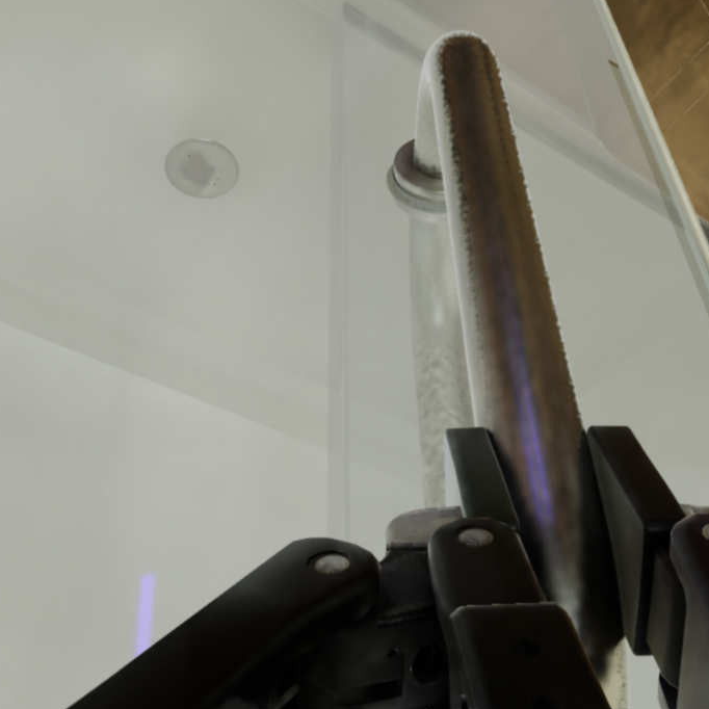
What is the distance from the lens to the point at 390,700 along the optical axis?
120mm

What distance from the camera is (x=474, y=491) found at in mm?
141

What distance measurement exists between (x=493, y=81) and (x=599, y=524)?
0.128 m

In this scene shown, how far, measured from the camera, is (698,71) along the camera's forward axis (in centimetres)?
55.9

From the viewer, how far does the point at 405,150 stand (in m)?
0.311

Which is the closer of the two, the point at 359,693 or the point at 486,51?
the point at 359,693

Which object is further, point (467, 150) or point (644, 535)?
point (467, 150)

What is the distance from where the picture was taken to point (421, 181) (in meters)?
0.299

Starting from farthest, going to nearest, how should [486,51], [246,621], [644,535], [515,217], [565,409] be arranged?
[486,51] > [515,217] > [565,409] > [644,535] > [246,621]

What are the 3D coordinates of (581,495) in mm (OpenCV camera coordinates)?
(36, 22, 151)

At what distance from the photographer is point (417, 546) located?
0.132m

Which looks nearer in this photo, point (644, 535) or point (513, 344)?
point (644, 535)

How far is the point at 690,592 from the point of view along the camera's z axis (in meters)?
0.114

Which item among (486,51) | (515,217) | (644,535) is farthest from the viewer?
(486,51)

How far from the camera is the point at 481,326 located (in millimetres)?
179

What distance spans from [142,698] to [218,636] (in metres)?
0.012

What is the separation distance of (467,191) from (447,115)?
0.106 feet

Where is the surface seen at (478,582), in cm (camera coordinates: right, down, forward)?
(1.5, 2.7, 11.2)

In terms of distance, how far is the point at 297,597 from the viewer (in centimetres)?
10.9

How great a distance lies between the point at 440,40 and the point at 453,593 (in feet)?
0.607

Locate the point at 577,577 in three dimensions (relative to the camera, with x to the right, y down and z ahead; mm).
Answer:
(33, 33, 142)

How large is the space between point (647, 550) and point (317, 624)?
0.167 feet

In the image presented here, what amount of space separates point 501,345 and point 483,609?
79 millimetres
